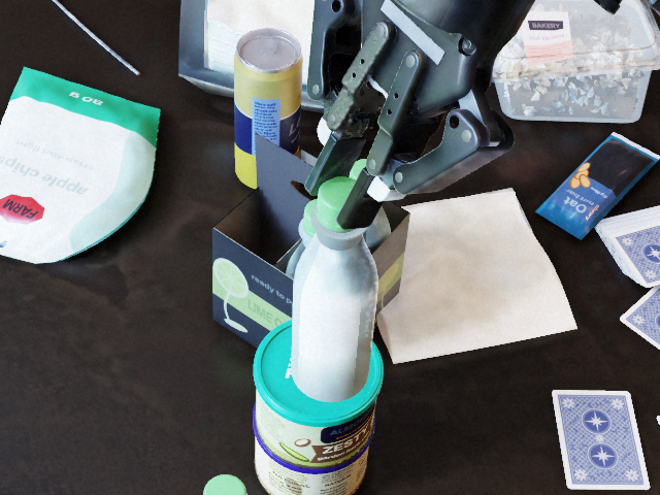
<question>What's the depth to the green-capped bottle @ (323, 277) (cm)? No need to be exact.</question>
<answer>approximately 66 centimetres</answer>
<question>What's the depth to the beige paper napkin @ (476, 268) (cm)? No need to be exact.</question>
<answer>approximately 102 centimetres</answer>
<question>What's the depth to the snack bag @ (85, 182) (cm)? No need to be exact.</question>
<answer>approximately 104 centimetres</answer>
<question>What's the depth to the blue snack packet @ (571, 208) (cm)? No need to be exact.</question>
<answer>approximately 107 centimetres</answer>
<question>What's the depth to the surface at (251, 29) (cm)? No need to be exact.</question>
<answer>approximately 109 centimetres</answer>
